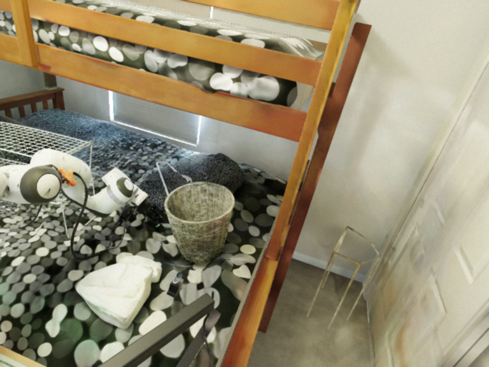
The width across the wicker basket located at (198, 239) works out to 0.253 m.
